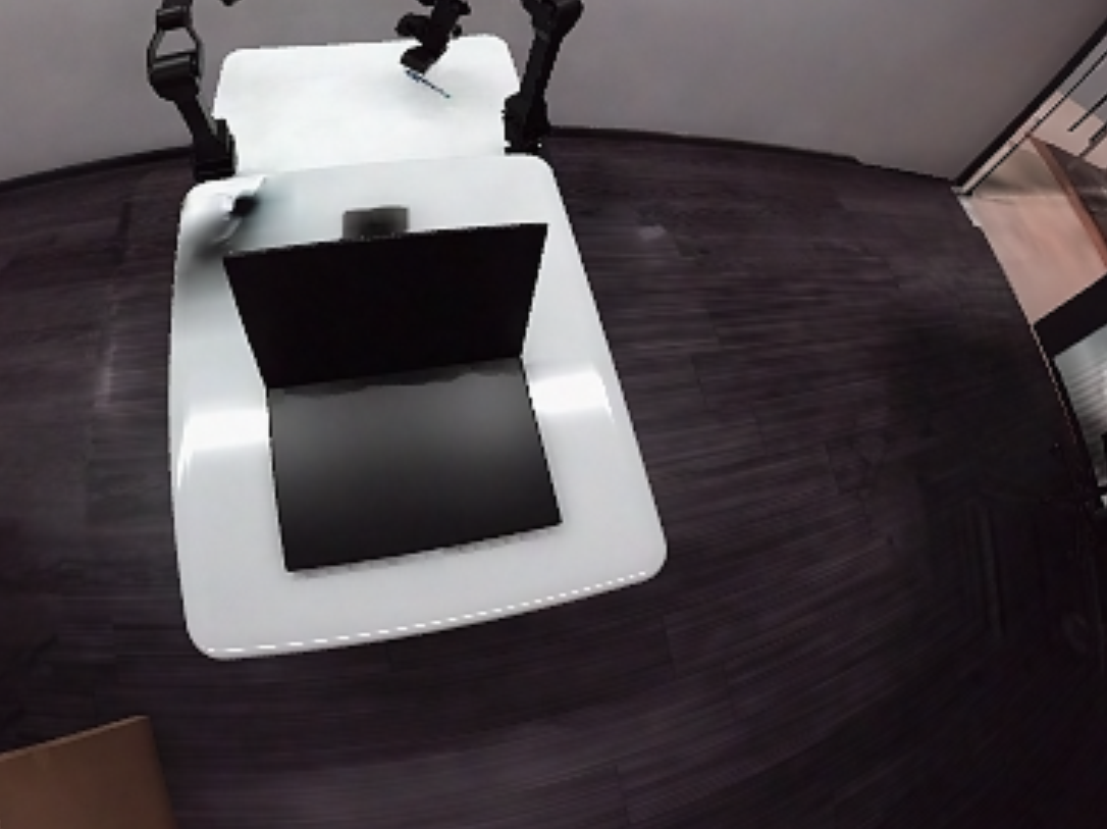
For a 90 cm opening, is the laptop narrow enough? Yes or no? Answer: yes
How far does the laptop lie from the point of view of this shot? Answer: approximately 82.0 cm
